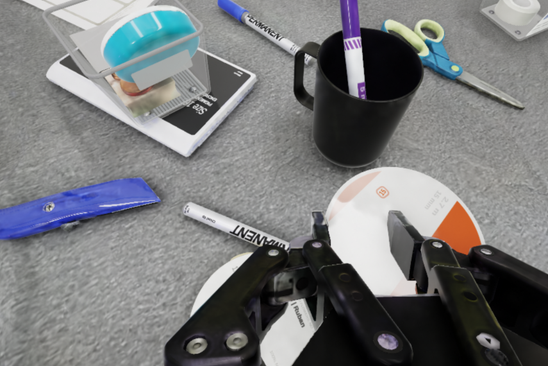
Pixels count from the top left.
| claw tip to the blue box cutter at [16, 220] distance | 27.9 centimetres |
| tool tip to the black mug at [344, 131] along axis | 8.6 centimetres |
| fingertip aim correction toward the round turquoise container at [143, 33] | left: 14.6 centimetres, up: 11.7 centimetres |
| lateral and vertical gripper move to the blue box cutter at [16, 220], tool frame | left: 26.7 centimetres, down: 2.6 centimetres |
